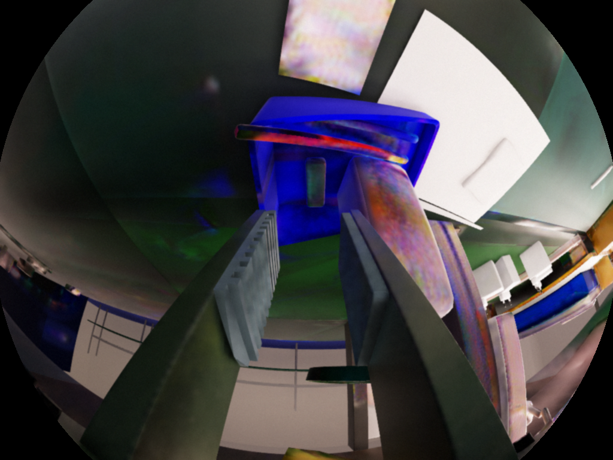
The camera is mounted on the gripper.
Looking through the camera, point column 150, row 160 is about 16 centimeters away.
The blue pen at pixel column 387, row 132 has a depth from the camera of 14 centimeters.
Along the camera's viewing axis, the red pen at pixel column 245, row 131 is 9 centimeters out.
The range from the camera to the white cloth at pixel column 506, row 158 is 14 centimeters.
